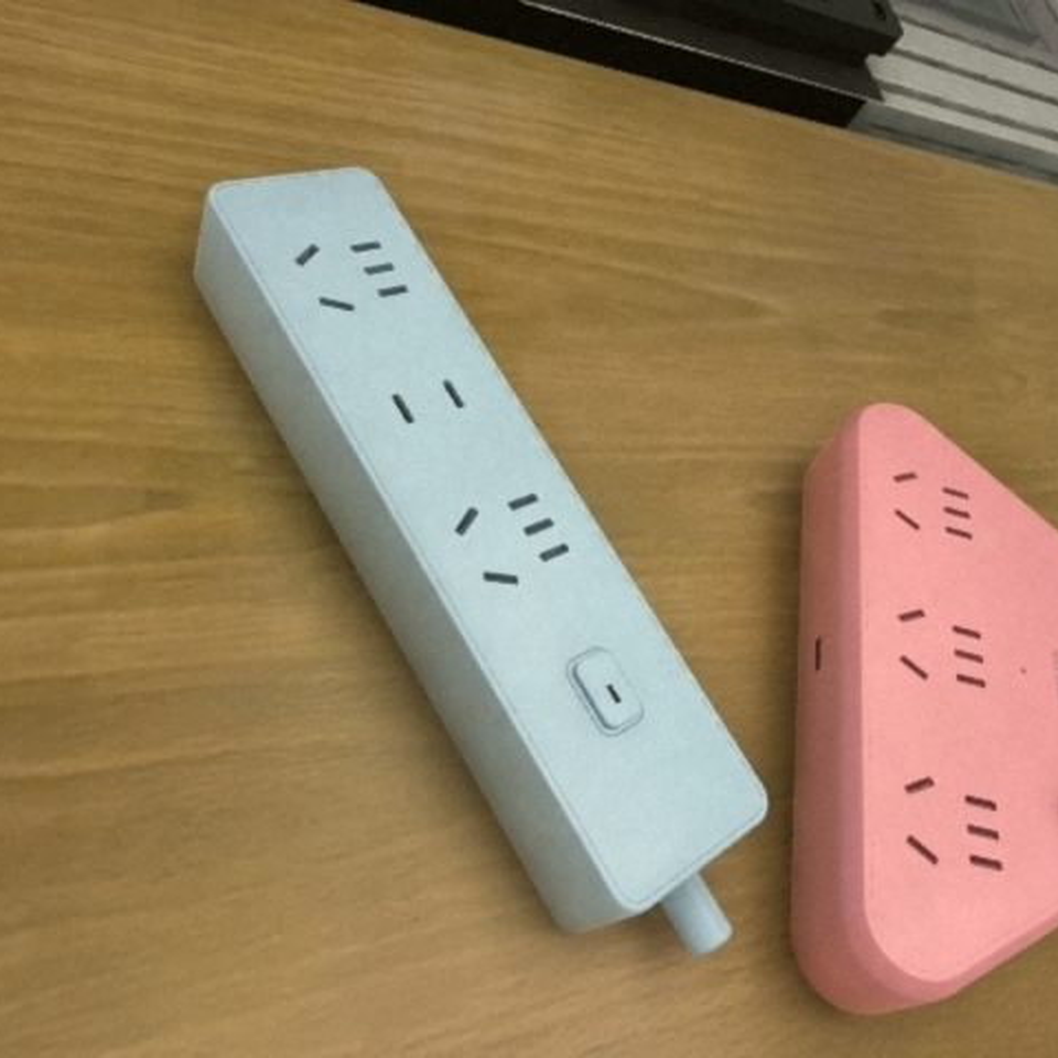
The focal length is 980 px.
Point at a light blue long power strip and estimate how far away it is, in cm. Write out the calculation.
Position in the image: (382, 349)
Opposite edges: (271, 176), (713, 949)
Size in the image = √((713 - 271)² + (949 - 176)²) = 890 px
Physical size ≈ 18.6 cm
Depth = focal length × physical size / size in the image = 980 × 18.6 / 890 = 20.5 cm
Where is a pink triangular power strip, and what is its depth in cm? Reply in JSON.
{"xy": [1045, 679], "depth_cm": 23.1}
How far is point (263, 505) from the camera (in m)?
0.212
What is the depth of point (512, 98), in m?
0.316
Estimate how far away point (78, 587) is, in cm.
18.8
